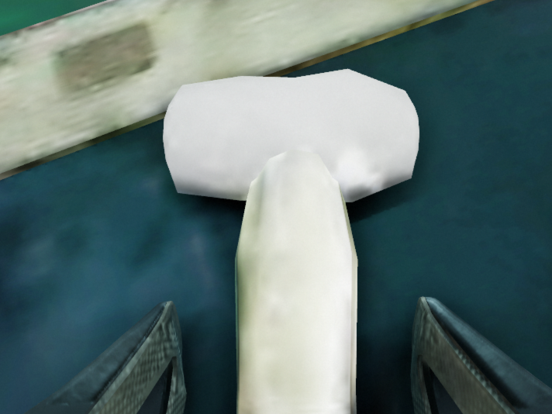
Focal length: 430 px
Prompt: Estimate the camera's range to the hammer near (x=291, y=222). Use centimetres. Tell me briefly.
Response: I'd say 8.9 centimeters.

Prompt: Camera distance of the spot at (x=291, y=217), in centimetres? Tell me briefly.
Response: Estimated at 9.0 centimeters.

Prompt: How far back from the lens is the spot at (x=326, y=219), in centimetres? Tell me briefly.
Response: 9.1 centimeters, roughly.

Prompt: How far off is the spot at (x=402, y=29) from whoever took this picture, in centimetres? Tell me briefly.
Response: Its depth is about 13.3 centimeters.

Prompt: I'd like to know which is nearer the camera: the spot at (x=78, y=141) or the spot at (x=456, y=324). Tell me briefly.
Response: The nearer one is the spot at (x=456, y=324).

